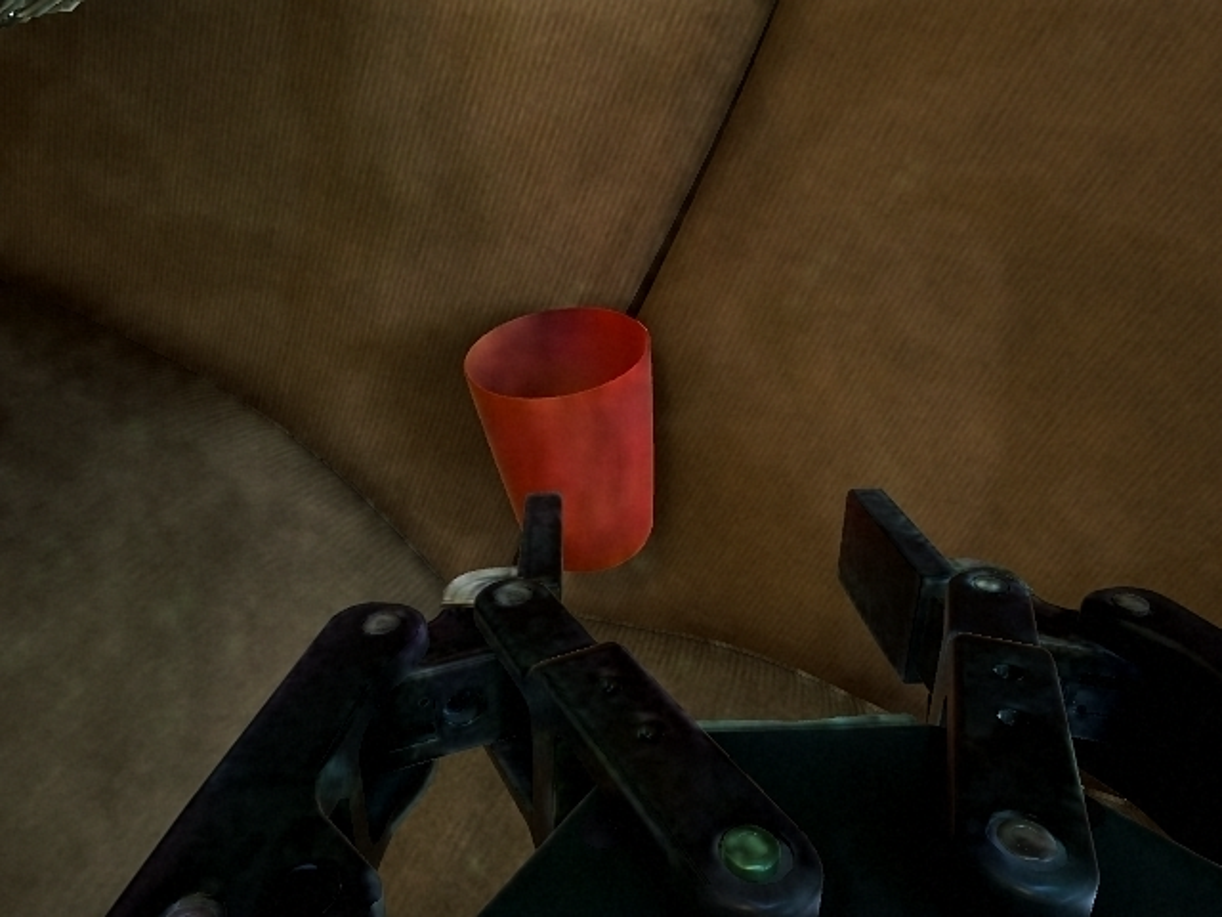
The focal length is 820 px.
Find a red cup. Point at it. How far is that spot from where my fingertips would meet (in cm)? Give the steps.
Where the fingertips would meet: pixel (699, 526), depth ≈ 17.4 cm
Red cup: pixel (547, 409), depth ≈ 29.3 cm
Ahead = object depth - fingertip depth = 29.3 - 17.4 = 11.9 cm
Right of the fingertips ≈ -4.1 cm
Down from the fingertips ≈ -3.2 cm
Distance = √(ahead² + right² + down²) = √(11.9² + (-4.1)² + (-3.2)²) = 13.0 cm
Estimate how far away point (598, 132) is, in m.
0.31
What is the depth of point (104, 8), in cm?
32.9
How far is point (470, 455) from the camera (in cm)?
39.2
